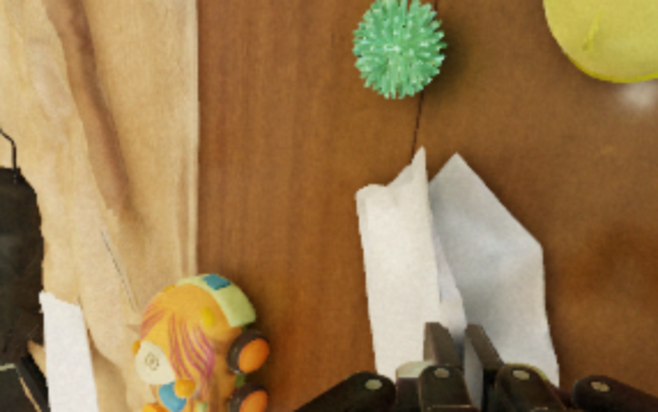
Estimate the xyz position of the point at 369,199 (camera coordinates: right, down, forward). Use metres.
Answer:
(0.022, -0.003, 0.233)

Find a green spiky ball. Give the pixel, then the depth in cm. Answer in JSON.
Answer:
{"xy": [387, 37], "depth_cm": 18.6}

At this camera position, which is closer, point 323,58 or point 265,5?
point 323,58

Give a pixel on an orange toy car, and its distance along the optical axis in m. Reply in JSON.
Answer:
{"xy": [194, 394], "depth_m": 0.316}

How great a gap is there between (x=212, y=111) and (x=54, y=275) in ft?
1.261

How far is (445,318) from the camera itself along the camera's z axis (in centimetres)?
15.3

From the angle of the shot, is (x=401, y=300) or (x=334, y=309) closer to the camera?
(x=401, y=300)

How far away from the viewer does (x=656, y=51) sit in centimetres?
13.1

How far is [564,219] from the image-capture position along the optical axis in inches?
6.90

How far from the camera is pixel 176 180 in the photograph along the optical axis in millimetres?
370

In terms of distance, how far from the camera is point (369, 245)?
0.782 feet

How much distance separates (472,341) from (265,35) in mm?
222

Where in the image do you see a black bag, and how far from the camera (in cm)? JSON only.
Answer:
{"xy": [17, 309], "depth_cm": 61.8}

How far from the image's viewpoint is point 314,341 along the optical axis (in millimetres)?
295

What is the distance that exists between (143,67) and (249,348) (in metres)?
0.230

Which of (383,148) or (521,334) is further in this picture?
(383,148)

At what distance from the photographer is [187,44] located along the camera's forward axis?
34.1 centimetres

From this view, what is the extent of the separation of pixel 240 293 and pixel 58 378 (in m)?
0.284

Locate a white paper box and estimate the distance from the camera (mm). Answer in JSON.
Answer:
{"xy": [58, 330], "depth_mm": 501}

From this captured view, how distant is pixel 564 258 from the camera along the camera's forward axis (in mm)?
176

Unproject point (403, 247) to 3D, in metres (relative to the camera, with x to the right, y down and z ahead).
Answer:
(0.036, 0.020, 0.212)
